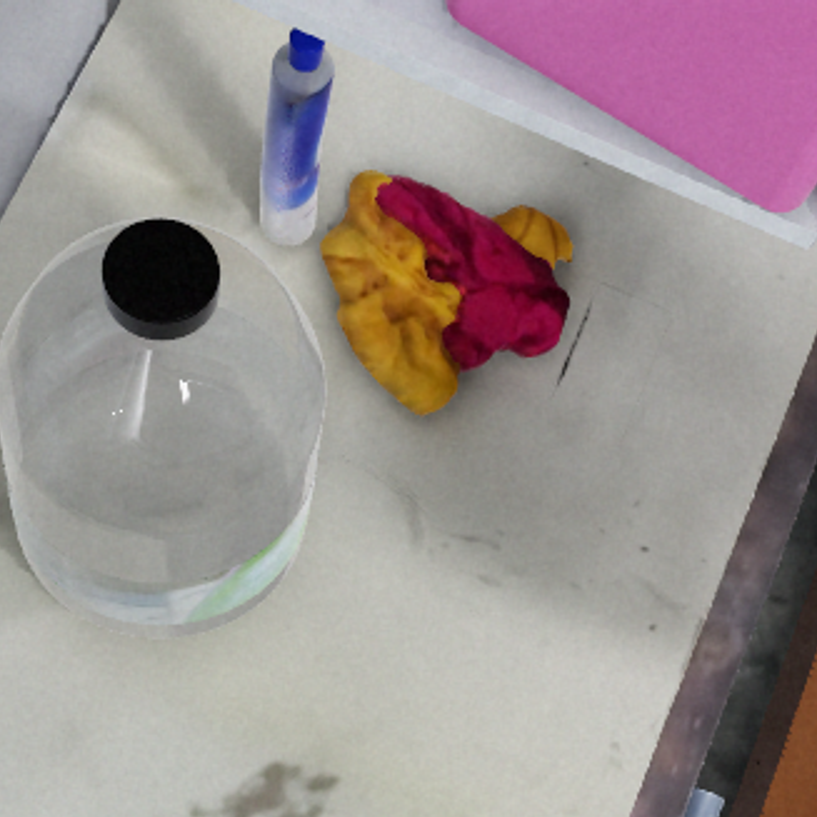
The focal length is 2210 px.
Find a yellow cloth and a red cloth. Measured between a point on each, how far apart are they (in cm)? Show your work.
Yellow cloth: at (381, 273), depth ≈ 125.1 cm
Red cloth: at (500, 286), depth ≈ 125.9 cm
Offset across the image ≈ 6.8 cm
Depth offset = 125.9 - 125.1 = 0.8 cm
Straight-line distance = √(offset across the image² + depth offset²) = √(6.8² + 0.8²) = 6.8 cm
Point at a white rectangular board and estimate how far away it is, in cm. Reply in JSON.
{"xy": [548, 108], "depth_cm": 82.5}
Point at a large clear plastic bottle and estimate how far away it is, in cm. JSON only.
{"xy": [121, 495], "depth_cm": 99.7}
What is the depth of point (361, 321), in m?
1.244
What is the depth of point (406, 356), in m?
1.235
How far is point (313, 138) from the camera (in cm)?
116.4
